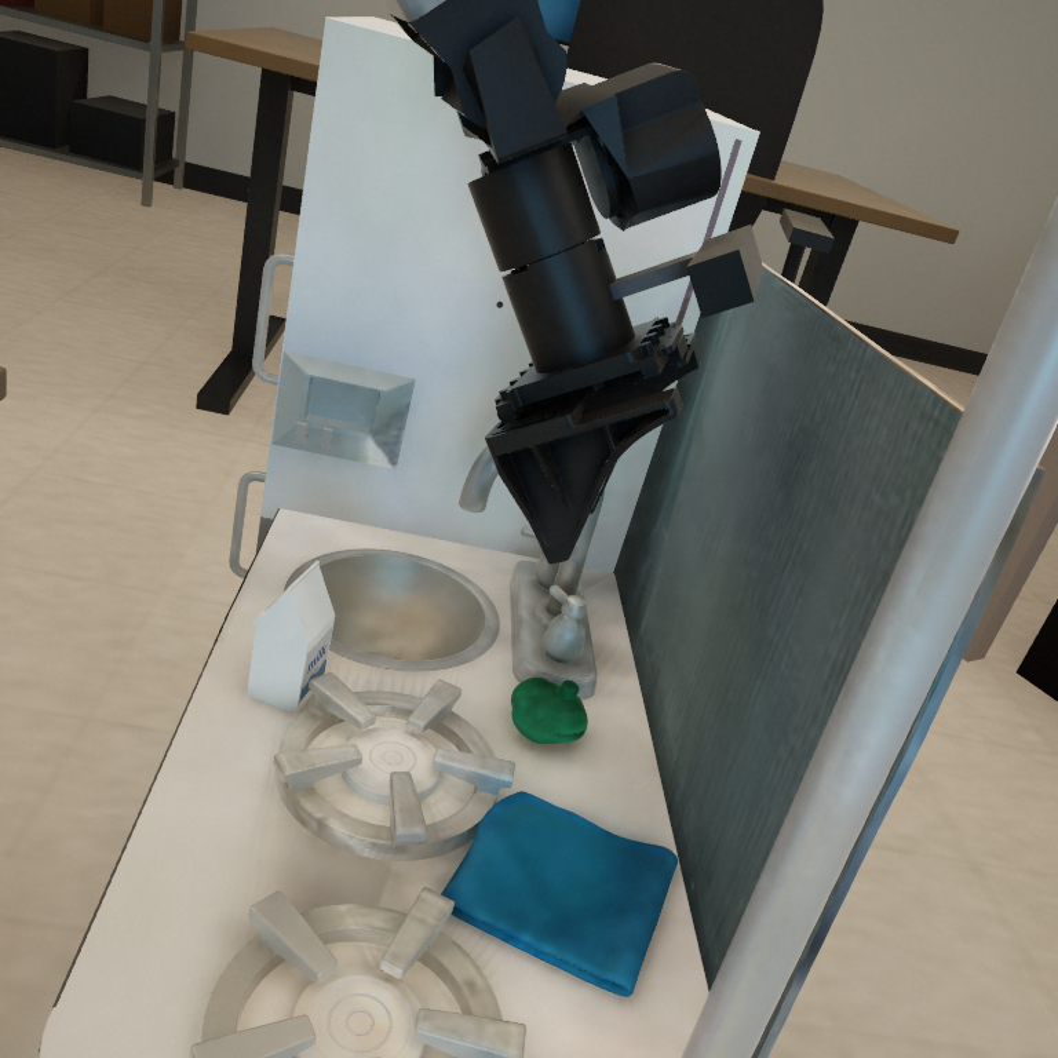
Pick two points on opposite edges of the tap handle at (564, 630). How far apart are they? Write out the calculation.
Real size ≈ 4.9 cm
Endpoints: (560, 662), (570, 595)
Apparent size = √((570 − 560)² + (662 − 595)²) = 68 px
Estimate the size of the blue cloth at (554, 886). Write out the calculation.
Real size ≈ 10.6 cm
Endpoints: (467, 852), (655, 926)
Apparent size = √((655 − 467)² + (926 − 852)²) = 202 px
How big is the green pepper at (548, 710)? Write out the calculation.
Real size ≈ 4.7 cm
Endpoints: (512, 710), (585, 710)
Apparent size = 585 − 512 = 73 px
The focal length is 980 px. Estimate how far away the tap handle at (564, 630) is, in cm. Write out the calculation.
Depth = focal length × real size / apparent size = 980 × 4.9 / 68 = 70.6 cm
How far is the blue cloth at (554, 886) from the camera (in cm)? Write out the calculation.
Depth = focal length × real size / apparent size = 980 × 10.6 / 202 = 51.4 cm
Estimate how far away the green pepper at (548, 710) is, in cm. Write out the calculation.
Depth = focal length × real size / apparent size = 980 × 4.7 / 73 = 63.1 cm
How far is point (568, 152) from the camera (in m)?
0.489
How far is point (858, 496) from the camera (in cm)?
45.4
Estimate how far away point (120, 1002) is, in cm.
41.8
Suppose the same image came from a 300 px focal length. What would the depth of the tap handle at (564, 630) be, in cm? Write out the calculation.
Depth = focal length × real size / apparent size = 300 × 4.9 / 68 = 21.6 cm
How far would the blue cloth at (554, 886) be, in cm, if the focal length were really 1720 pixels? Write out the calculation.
Depth = focal length × real size / apparent size = 1720 × 10.6 / 202 = 90.3 cm
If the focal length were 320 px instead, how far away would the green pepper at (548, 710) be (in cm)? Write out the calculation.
Depth = focal length × real size / apparent size = 320 × 4.7 / 73 = 20.6 cm
